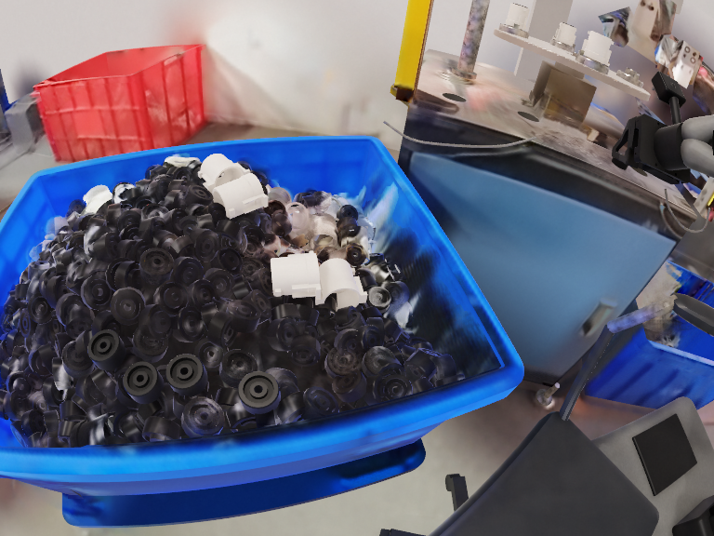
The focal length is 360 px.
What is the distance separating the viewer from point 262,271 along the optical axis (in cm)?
31.6

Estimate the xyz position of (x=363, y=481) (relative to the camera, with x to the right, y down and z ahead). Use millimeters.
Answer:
(7, 257, 382)

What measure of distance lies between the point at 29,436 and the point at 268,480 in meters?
0.271

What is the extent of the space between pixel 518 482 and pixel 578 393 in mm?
155

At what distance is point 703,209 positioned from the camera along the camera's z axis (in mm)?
385

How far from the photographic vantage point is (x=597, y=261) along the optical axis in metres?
0.524

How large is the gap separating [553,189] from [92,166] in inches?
26.29

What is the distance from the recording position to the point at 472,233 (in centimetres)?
57.3

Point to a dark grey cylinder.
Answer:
(200, 426)

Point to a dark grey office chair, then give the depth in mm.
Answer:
(544, 500), 340 mm

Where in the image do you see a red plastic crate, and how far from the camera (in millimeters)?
(91, 110), 1196 millimeters

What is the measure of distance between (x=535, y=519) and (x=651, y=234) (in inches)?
18.35

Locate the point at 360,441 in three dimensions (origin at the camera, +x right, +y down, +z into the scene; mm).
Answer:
(2, 114, 217)

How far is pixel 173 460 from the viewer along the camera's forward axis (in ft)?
0.580

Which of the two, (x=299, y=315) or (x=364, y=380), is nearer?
(x=364, y=380)

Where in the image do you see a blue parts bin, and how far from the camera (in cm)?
[118,468], 16.3 cm

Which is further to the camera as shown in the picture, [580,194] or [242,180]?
[580,194]

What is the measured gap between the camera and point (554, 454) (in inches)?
15.14

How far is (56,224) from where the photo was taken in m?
0.366

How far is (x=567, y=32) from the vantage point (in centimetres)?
53.1

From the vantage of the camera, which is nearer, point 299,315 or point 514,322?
point 299,315
